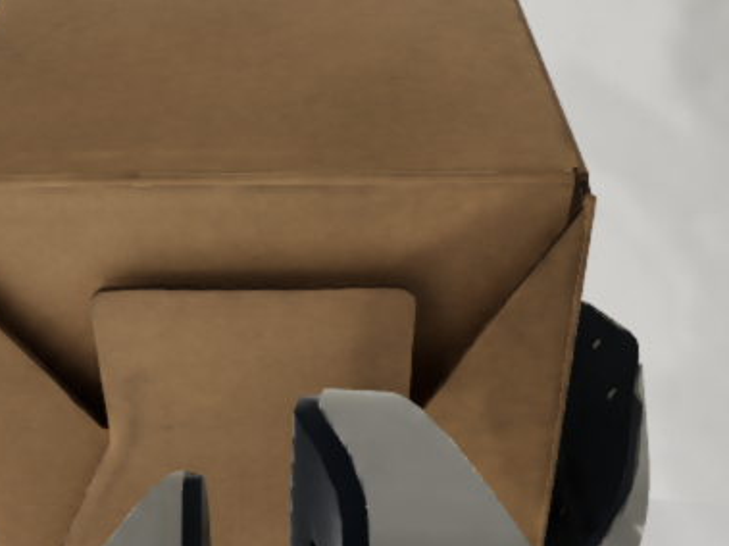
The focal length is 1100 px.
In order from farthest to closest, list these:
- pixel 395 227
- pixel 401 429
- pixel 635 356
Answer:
pixel 635 356, pixel 395 227, pixel 401 429

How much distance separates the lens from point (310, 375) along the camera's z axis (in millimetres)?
137

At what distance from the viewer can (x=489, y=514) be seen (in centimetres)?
8.6

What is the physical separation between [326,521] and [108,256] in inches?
2.02

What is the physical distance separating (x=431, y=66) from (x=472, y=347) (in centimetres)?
3.7

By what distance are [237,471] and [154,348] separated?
0.076ft

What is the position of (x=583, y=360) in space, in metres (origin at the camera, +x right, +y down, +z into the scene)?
(0.037, 0.015, 0.188)

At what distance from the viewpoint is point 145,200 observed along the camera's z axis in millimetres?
123

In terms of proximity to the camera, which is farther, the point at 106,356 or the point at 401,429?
the point at 106,356

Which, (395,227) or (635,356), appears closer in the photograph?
(395,227)

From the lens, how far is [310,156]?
0.413 feet

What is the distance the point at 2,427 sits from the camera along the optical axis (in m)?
0.140

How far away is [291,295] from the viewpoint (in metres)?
0.130

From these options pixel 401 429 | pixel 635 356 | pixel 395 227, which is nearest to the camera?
pixel 401 429

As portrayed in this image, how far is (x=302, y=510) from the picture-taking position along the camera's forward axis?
9.7 centimetres

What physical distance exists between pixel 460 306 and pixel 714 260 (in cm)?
25.1

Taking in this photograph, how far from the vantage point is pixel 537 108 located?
0.450ft

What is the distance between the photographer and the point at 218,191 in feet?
0.402

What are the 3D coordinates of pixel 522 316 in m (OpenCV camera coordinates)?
(0.019, 0.005, 0.133)

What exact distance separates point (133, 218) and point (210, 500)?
45 mm

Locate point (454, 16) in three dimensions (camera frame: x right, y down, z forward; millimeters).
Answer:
(13, -36, 161)

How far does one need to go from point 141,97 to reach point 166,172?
0.77 inches
